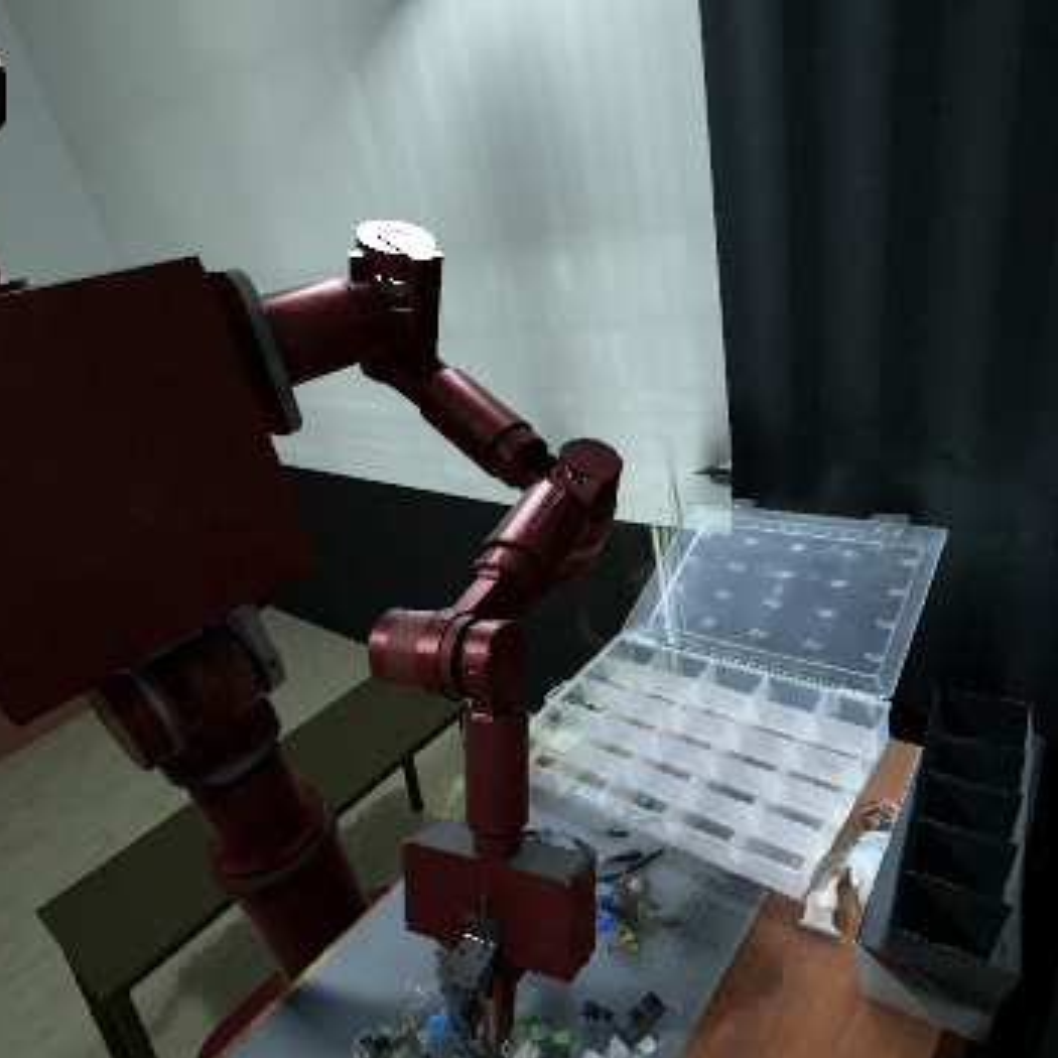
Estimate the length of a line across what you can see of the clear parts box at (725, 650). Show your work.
True size ≈ 34.4 cm
Opposite edges: (632, 609), (888, 722)
Apparent size = √((888 − 632)² + (722 − 609)²) = 280 px
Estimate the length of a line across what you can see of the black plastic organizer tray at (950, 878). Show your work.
True size ≈ 10.6 cm
Opposite edges: (889, 836), (1024, 880)
Apparent size = √((1024 − 889)² + (880 − 836)²) = 142 px
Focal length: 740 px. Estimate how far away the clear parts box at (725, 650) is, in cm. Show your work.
Depth = focal length × true size ÷ apparent size = 740 × 34.4 ÷ 280 = 90.9 cm
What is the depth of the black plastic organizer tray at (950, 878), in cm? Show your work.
Depth = focal length × true size ÷ apparent size = 740 × 10.6 ÷ 142 = 55.2 cm
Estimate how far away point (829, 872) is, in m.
0.631
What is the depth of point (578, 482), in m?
0.720
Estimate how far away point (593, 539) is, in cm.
76.4
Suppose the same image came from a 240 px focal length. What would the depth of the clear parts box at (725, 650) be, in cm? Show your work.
Depth = focal length × true size ÷ apparent size = 240 × 34.4 ÷ 280 = 29.5 cm
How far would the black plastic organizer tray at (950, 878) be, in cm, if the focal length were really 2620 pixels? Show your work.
Depth = focal length × true size ÷ apparent size = 2620 × 10.6 ÷ 142 = 195.6 cm
